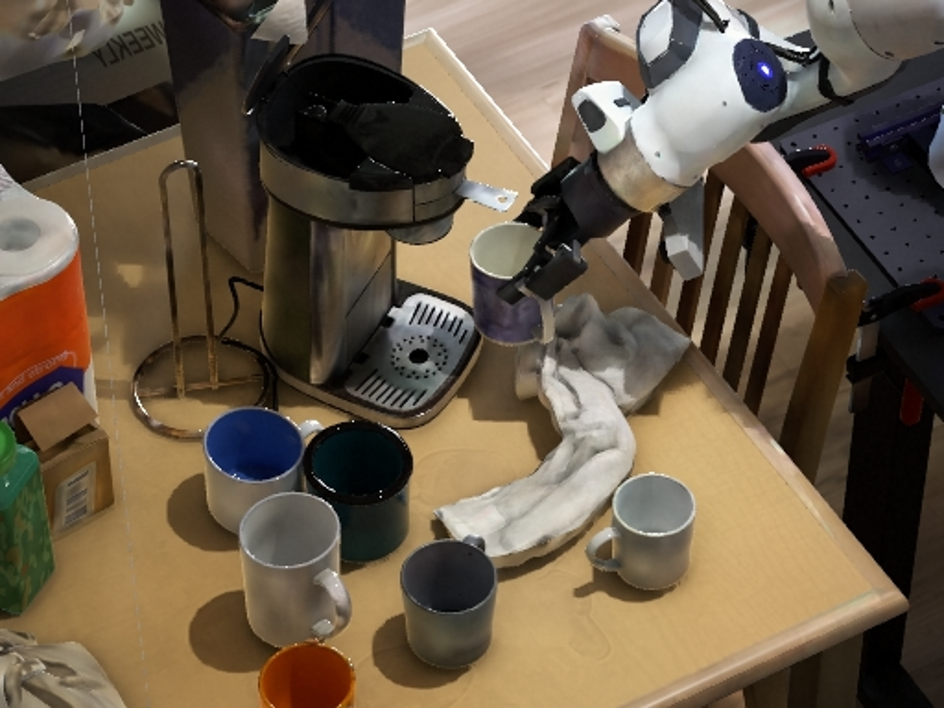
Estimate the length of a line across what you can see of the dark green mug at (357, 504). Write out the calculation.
True size: about 13.3 cm
Opposite edges: (357, 420), (357, 562)
Size in pixels = 562 - 420 = 142 px
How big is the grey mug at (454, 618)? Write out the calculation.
True size: about 11.7 cm
Opposite edges: (443, 540), (461, 667)
Size in pixels = sqrt((461 - 443)^2 + (667 - 540)^2) = 128 px
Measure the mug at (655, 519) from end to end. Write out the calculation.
True size: about 10.6 cm
Opposite edges: (625, 580), (676, 479)
Size in pixels = sqrt((676 - 625)^2 + (580 - 479)^2) = 113 px
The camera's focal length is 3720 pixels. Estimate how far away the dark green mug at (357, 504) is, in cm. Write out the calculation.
Distance from the camera = focal length * true size / size in pixels = 3720 * 13.3 / 142 = 348.4 cm
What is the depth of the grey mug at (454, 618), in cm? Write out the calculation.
Distance from the camera = focal length * true size / size in pixels = 3720 * 11.7 / 128 = 340.0 cm
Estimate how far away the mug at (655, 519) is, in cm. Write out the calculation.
Distance from the camera = focal length * true size / size in pixels = 3720 * 10.6 / 113 = 349.0 cm
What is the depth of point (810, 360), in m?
3.667
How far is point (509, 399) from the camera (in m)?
3.635
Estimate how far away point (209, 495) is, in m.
3.508
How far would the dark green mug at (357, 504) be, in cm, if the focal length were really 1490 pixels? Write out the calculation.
Distance from the camera = focal length * true size / size in pixels = 1490 * 13.3 / 142 = 139.6 cm
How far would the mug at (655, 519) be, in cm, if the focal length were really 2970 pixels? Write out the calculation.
Distance from the camera = focal length * true size / size in pixels = 2970 * 10.6 / 113 = 278.6 cm
